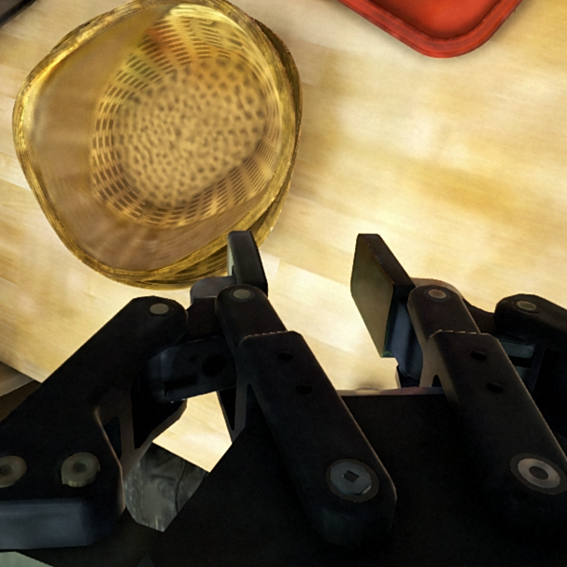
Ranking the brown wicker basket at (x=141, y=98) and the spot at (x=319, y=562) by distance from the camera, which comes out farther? the brown wicker basket at (x=141, y=98)
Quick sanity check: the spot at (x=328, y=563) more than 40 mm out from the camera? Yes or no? yes
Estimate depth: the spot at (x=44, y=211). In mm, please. approximately 390 mm
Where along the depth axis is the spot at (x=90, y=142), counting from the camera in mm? approximately 407 mm
